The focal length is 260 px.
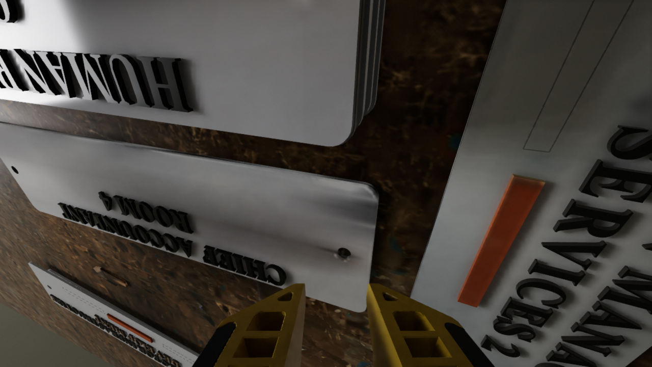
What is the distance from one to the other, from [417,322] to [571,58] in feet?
0.394

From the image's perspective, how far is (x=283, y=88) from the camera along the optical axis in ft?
0.336

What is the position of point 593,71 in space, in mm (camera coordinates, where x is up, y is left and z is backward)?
(45, -106, -103)

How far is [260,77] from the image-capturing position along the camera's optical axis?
10.4 cm

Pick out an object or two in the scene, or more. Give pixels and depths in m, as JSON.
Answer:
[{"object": "brown shard", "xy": [110, 277], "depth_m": 0.385}, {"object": "white sign board", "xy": [159, 352], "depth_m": 0.440}]

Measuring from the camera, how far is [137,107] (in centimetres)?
13.5

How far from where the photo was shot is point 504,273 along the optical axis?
6.24 inches

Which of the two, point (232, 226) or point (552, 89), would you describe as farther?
point (232, 226)

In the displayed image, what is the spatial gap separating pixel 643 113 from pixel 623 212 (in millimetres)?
47

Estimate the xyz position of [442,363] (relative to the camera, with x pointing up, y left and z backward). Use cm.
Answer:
(-5.0, -3.2, -7.1)

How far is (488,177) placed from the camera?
13.5 centimetres

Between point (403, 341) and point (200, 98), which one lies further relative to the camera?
point (200, 98)

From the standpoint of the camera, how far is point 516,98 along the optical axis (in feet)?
0.379

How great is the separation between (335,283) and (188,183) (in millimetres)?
151

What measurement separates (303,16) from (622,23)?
4.56 inches

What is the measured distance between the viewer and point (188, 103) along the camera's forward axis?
0.122 m

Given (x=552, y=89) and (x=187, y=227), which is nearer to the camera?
(x=552, y=89)

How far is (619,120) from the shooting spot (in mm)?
107
